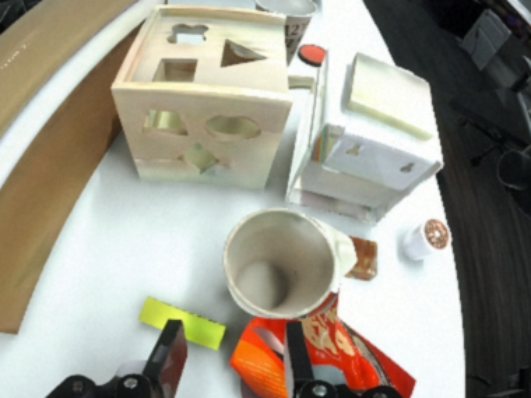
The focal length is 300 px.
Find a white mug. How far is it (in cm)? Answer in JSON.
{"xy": [263, 274], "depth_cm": 30.5}
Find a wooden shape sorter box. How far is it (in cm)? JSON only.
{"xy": [215, 141], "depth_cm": 26.7}
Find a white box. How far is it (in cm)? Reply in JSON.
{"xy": [375, 164], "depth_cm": 24.3}
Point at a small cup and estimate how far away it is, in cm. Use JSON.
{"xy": [426, 242], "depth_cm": 30.1}
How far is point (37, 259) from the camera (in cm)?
25.4
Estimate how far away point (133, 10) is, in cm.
25.4
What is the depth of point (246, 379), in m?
0.240
